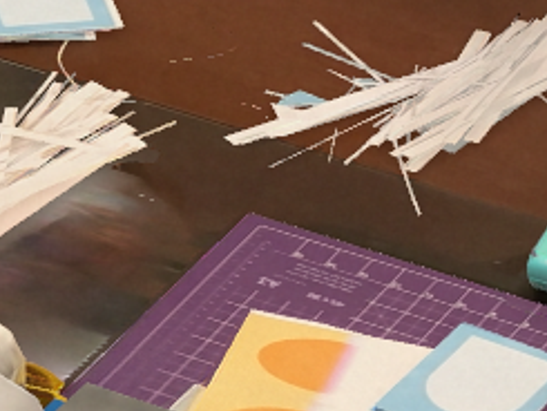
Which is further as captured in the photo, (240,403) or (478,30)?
(478,30)

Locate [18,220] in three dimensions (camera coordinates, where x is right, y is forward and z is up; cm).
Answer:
(-18.1, 411.3, -1.0)

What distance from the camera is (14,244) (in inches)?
160.92

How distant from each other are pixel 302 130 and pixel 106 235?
0.681 ft

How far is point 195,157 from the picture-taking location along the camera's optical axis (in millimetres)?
4197

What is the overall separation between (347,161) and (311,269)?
15.2cm

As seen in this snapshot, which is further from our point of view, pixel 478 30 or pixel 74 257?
pixel 478 30

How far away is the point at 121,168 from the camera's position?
4.18 m

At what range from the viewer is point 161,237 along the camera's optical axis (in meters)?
4.10

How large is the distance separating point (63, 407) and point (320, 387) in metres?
0.21

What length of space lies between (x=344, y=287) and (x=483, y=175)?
0.19 meters

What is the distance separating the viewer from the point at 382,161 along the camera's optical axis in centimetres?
419.9

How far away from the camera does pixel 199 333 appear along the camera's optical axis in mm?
3989

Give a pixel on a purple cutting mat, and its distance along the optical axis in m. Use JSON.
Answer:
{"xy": [152, 347], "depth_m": 3.973}

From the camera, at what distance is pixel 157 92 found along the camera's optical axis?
14.026 feet

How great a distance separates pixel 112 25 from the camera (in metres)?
4.34

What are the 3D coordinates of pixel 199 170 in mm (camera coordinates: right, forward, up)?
(-53, 4181, 25)
